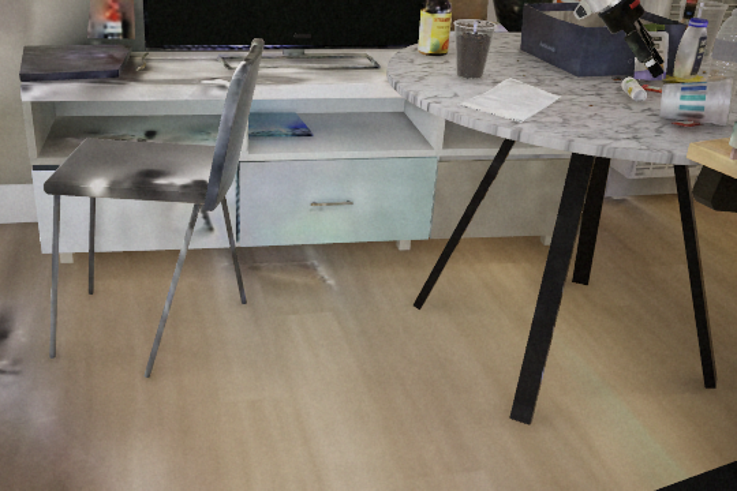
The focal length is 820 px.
Prompt: If I'm looking through this camera, how far away is the grey chair at 171,167 (centimetres)? Use a full sentence.
Response: The grey chair at 171,167 has a depth from the camera of 203 centimetres.

Prompt: Would you mind estimating how wide the cup at 703,107 is (centimetres)? Use a full sentence.
Response: Edge to edge, the cup at 703,107 spans 8 centimetres.

Prompt: What's the z-distance of the white paper at 500,100 from the camera (centimetres)? Use a full sentence.
Response: The distance from the camera to the white paper at 500,100 comes out to 173 centimetres.

